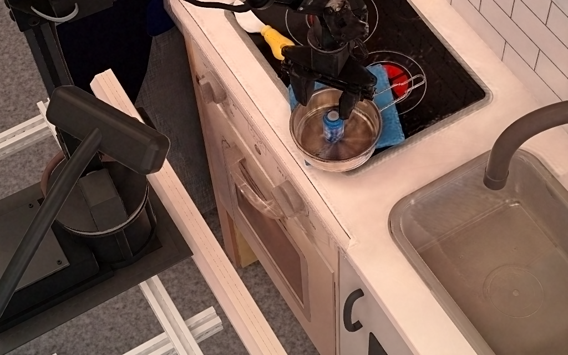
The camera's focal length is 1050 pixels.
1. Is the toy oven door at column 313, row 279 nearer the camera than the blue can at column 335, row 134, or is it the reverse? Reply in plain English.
The closer one is the blue can.
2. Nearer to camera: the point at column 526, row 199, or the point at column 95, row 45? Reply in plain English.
The closer one is the point at column 526, row 199.
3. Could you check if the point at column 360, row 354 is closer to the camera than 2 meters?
yes
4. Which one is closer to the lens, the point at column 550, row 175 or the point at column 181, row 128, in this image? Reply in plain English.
The point at column 550, row 175, by the look of it.
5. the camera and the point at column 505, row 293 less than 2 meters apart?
yes
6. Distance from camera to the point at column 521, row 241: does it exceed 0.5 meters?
yes
